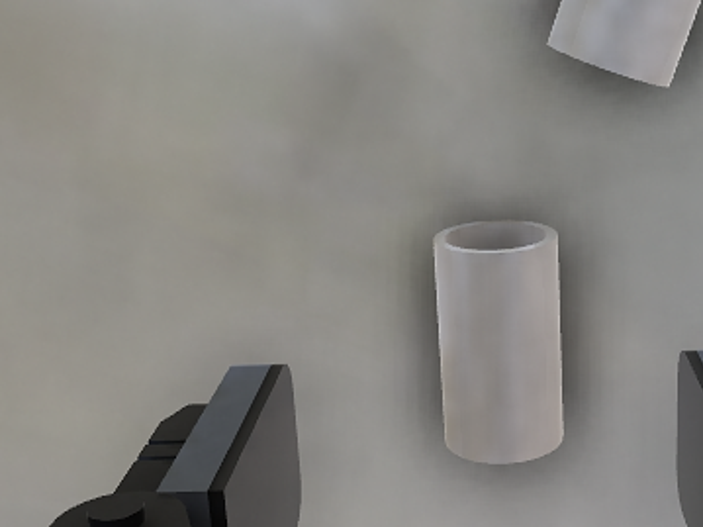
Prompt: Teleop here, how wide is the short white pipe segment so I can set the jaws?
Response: 1.9 centimeters

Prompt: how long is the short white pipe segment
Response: 3.9 centimeters

